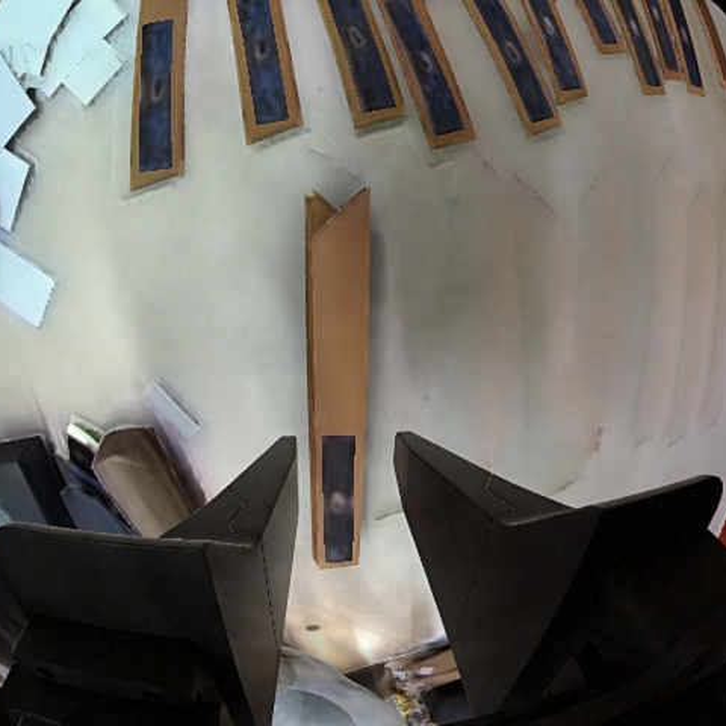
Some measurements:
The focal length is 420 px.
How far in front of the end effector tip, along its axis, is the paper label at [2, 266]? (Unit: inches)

1.3

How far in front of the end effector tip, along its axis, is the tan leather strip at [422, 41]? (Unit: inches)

1.3

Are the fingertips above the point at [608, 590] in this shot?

yes

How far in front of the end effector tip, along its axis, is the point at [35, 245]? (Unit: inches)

1.4

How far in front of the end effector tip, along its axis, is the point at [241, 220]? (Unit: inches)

1.4

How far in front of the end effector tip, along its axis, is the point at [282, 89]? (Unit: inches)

1.3

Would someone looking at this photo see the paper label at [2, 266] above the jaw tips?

yes

